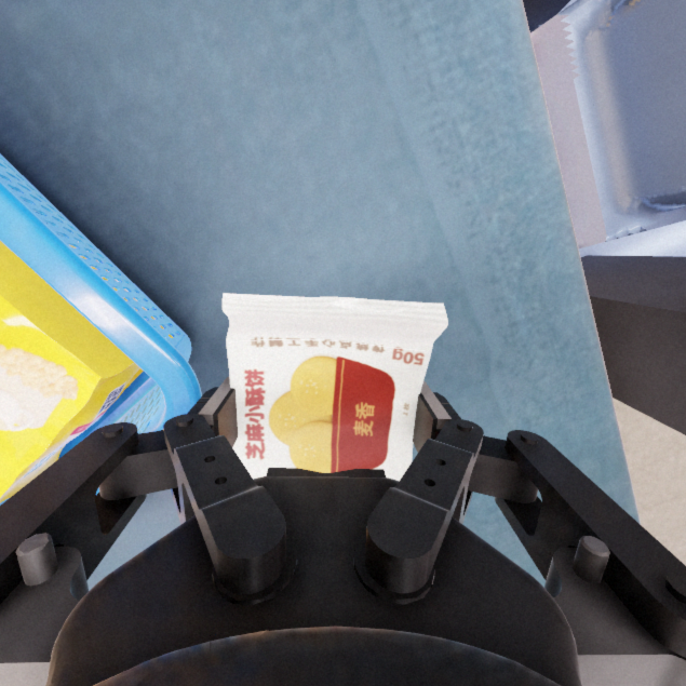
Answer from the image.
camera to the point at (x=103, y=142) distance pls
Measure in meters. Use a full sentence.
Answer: From the viewpoint of this photo, the point at (x=103, y=142) is 0.220 meters away.
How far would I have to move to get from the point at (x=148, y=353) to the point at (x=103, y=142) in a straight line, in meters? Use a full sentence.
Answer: The point at (x=148, y=353) and the point at (x=103, y=142) are 0.169 meters apart.
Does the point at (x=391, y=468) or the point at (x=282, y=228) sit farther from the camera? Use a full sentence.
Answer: Of the point at (x=391, y=468) and the point at (x=282, y=228), the one sitting further away is the point at (x=282, y=228).
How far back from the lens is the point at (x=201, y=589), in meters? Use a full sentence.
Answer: The estimated depth of the point at (x=201, y=589) from the camera is 0.056 meters.
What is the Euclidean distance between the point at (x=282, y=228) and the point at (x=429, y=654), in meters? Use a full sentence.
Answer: The estimated distance from the point at (x=429, y=654) to the point at (x=282, y=228) is 0.242 meters.
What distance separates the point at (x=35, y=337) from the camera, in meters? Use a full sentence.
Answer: Looking through the camera, the point at (x=35, y=337) is about 0.174 meters away.
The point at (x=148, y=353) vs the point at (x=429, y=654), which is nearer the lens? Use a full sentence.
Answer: When the point at (x=148, y=353) and the point at (x=429, y=654) are compared by distance to the camera, the closer is the point at (x=429, y=654).
